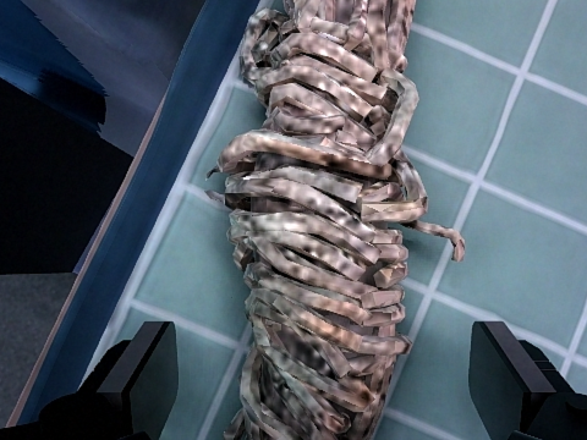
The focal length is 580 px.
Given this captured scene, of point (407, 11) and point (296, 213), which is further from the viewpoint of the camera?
point (407, 11)

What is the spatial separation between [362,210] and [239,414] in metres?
0.07

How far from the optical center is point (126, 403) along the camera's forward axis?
0.382ft

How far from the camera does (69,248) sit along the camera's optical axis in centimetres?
59.4

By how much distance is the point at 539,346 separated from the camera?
0.591 feet

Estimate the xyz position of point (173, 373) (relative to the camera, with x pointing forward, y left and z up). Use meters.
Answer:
(0.150, 0.031, -0.039)

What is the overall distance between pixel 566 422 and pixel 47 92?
25.40 inches

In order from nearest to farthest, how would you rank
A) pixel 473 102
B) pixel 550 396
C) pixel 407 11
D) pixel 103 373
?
pixel 550 396, pixel 103 373, pixel 407 11, pixel 473 102

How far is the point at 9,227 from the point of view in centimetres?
46.7

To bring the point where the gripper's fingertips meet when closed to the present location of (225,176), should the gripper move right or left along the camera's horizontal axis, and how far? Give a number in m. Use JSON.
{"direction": "left", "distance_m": 0.030}

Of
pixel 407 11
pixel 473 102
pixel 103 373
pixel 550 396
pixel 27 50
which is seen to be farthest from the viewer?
pixel 27 50

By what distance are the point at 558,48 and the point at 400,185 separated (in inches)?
3.04

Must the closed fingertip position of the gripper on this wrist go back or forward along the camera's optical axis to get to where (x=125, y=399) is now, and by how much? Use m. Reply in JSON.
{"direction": "back", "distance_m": 0.040}

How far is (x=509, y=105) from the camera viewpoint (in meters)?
0.19

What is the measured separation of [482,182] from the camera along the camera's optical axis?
184mm

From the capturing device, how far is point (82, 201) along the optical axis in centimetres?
56.7

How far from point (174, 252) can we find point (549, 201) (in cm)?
12.1

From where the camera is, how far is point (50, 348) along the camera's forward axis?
0.628ft

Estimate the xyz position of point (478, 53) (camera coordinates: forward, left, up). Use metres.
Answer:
(0.187, -0.060, 0.054)

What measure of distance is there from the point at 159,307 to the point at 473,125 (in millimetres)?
116

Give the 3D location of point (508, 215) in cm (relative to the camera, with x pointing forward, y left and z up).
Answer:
(18.3, -6.9, 0.1)

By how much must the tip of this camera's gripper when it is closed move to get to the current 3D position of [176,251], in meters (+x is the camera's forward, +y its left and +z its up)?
(0.030, 0.045, 0.025)

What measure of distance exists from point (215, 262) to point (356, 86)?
0.07 meters

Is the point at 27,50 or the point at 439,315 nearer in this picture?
the point at 439,315

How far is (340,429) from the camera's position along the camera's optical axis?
14.7 cm

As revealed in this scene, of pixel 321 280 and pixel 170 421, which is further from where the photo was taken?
pixel 170 421

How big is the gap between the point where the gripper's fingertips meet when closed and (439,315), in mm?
46
